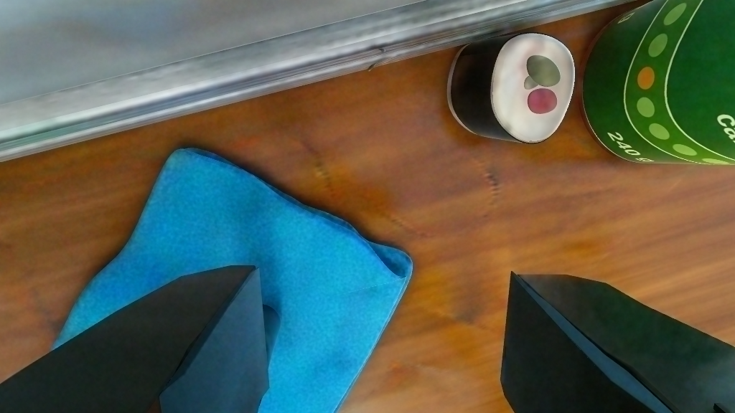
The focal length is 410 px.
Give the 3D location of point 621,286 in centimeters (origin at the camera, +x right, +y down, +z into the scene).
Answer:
(11.5, 3.6, 18.7)

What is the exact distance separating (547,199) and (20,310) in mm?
217

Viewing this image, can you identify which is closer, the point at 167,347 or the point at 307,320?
the point at 167,347

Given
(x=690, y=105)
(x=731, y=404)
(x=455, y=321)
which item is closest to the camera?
(x=731, y=404)

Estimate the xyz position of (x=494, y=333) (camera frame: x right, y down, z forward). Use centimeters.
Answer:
(5.6, 5.6, 18.3)

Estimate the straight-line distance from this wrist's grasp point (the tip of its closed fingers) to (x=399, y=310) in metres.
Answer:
0.103

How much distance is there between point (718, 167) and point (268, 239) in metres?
0.199

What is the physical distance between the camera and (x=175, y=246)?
0.156m

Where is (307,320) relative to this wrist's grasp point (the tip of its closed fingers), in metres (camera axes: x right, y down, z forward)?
(-0.027, 0.024, 0.090)

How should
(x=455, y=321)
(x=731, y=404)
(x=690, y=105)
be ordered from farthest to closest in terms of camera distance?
(x=455, y=321) → (x=690, y=105) → (x=731, y=404)

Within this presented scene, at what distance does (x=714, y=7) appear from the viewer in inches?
4.54

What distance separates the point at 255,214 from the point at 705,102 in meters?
0.149

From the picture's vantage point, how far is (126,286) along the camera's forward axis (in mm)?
155

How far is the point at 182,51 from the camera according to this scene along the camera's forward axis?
109mm

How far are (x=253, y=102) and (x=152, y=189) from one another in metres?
0.050

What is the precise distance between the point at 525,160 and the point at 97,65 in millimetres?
153

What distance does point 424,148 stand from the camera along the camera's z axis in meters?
0.169

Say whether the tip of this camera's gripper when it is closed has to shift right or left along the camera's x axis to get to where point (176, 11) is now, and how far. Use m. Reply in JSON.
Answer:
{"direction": "left", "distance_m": 0.042}

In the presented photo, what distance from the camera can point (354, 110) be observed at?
16.4 centimetres

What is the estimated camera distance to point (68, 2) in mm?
72

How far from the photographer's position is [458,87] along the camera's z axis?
0.158m

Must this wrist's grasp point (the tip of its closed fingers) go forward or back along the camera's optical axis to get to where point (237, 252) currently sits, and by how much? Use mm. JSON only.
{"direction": "forward", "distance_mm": 83}

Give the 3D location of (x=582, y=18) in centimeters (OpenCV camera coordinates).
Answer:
(8.9, -7.8, 17.0)

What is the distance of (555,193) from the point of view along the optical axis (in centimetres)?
17.8

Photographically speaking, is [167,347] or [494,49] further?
[494,49]

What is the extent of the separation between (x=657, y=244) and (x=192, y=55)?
202 millimetres

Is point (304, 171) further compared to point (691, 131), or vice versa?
point (304, 171)
